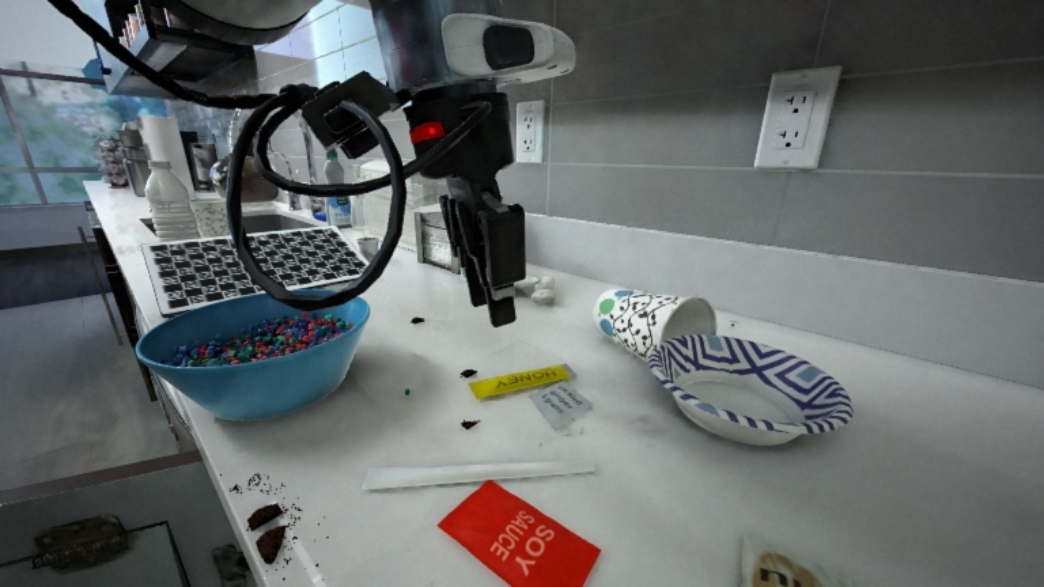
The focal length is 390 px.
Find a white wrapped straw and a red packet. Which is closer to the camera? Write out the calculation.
White wrapped straw: at (441, 472), depth ~ 26.6 cm
Red packet: at (484, 526), depth ~ 22.9 cm
Comparison: 22.9 < 26.6
Closer: red packet
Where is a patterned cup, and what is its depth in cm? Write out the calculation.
Location: (636, 314)
Edges: (592, 322), (716, 331)
Size in pixels = sqrt((716 - 592)**2 + (331 - 322)**2) = 124 px
True size ~ 13.3 cm
Depth = focal length * true size / size in pixels = 390 * 13.3 / 124 = 41.8 cm
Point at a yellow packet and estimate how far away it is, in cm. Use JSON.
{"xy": [494, 387], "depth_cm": 36.4}
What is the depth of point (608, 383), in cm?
38.6
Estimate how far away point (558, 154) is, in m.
0.735
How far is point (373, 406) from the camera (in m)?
0.344
